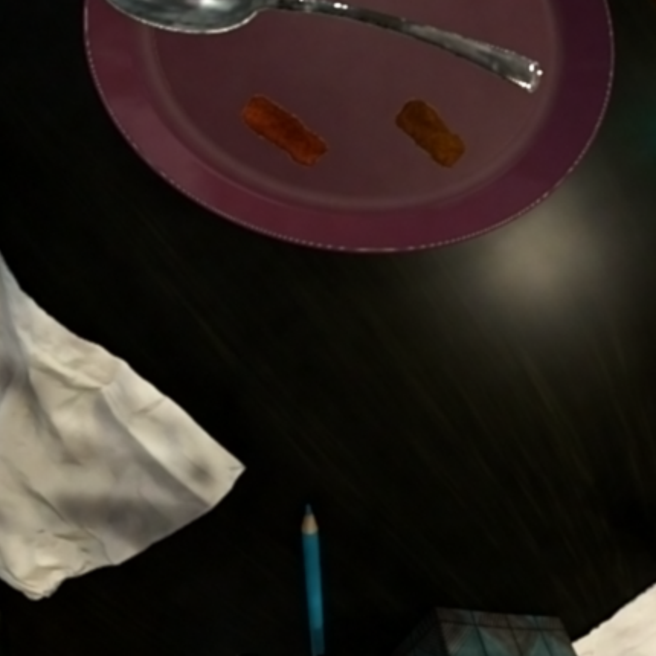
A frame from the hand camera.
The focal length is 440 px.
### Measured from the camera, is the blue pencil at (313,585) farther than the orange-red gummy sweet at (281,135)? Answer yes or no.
Yes.

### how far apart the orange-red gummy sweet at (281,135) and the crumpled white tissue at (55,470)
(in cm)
~16.8 cm.

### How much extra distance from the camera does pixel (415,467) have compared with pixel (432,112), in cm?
~4.9 cm.

